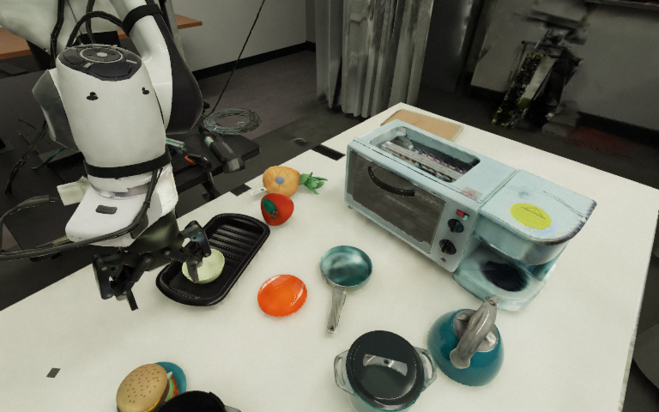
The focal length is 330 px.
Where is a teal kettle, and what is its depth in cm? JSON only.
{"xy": [477, 372], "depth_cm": 51.7}
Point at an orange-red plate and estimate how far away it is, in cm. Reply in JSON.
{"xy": [270, 298], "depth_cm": 65.2}
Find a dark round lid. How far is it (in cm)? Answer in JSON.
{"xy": [372, 358], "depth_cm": 47.4}
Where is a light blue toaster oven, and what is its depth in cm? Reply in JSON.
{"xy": [529, 221], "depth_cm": 54.2}
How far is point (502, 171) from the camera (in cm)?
65.7
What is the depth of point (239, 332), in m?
0.600
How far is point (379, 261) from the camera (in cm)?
73.8
